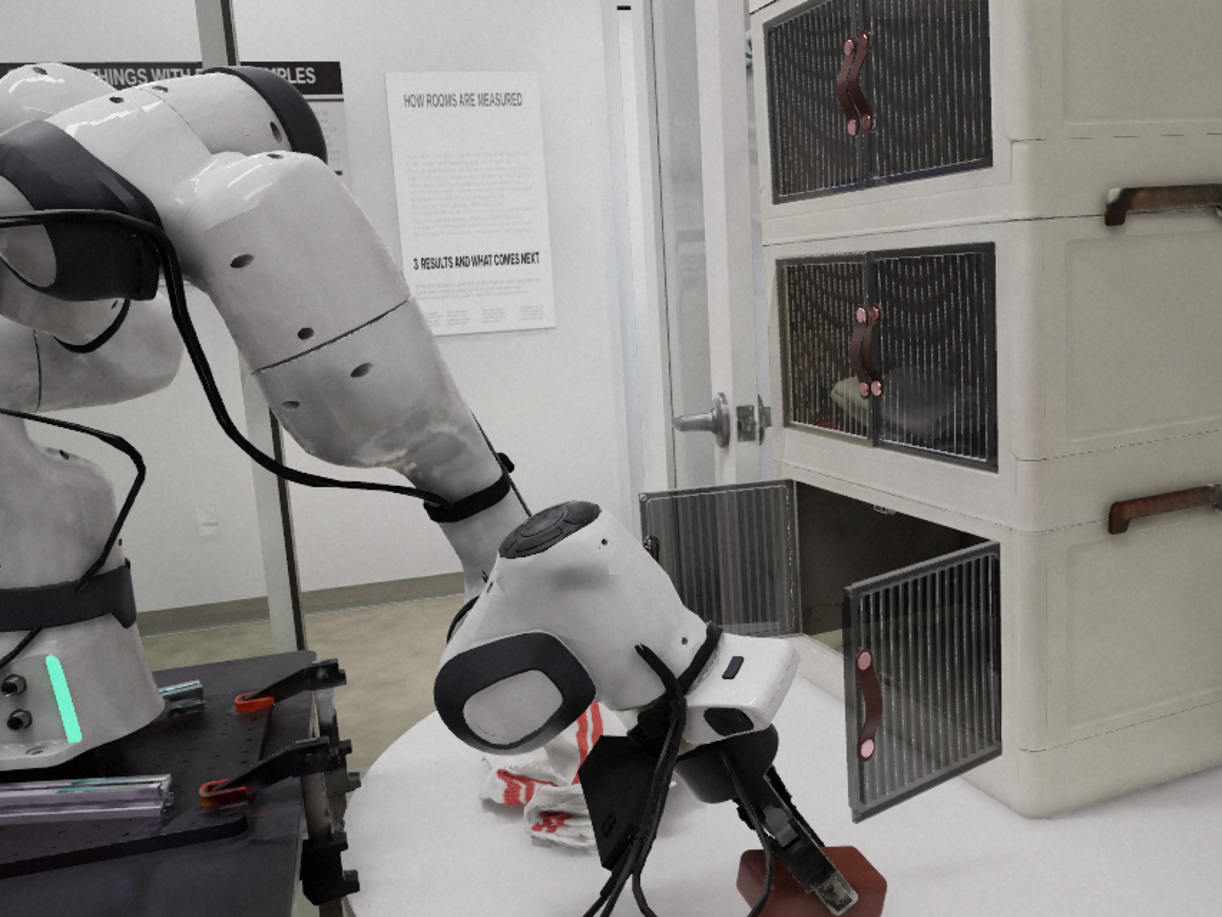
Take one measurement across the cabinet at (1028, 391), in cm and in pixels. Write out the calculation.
True size ≈ 26.4 cm
Edges: (1020, 220), (1036, 532)
Size in pixels = √((1036 − 1020)² + (532 − 220)²) = 312 px
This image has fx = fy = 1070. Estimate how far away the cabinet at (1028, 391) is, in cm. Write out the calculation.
Distance = focal length × true size ÷ size in pixels = 1070 × 26.4 ÷ 312 = 90.5 cm
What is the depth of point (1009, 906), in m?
0.844
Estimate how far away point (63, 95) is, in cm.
68.2
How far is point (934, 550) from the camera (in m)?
1.454
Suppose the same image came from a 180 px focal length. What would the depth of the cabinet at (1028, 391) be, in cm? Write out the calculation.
Distance = focal length × true size ÷ size in pixels = 180 × 26.4 ÷ 312 = 15.2 cm
